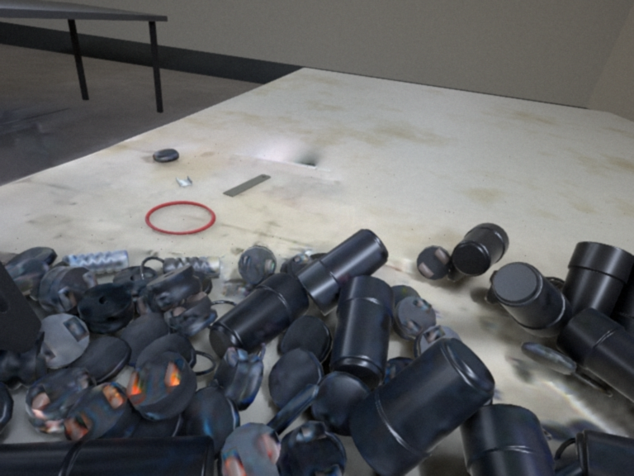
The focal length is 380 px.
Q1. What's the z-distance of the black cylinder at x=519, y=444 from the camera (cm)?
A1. around 11.0 cm

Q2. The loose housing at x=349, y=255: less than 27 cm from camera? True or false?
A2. true

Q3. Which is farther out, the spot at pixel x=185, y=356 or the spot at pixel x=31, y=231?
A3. the spot at pixel x=31, y=231

